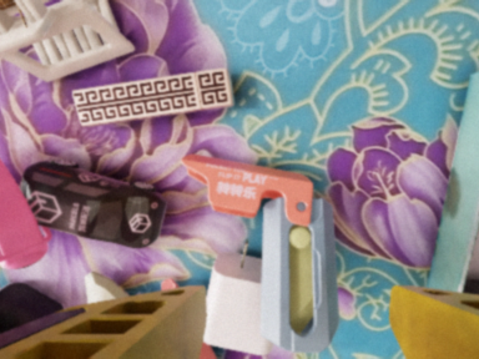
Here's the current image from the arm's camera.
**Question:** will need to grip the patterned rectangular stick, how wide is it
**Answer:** ~0.7 in

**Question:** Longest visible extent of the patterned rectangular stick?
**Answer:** ~3.2 in

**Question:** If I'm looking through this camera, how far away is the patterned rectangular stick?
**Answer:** ~5.2 in

